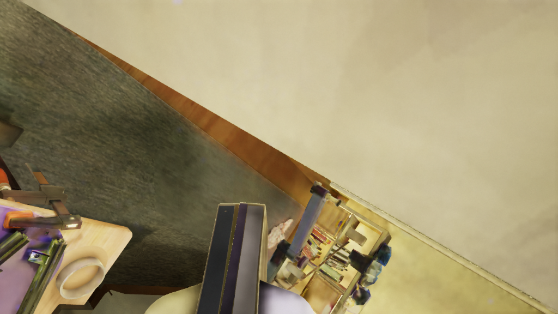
How far forward along the approach axis does the spot at pixel 458,23 sit relative to the gripper's fingertips? Approximately 8 mm.
Depth estimate for the spot at pixel 368,120, please. Approximately 100 mm.
do i go right to grab the spot at pixel 432,168? Yes.
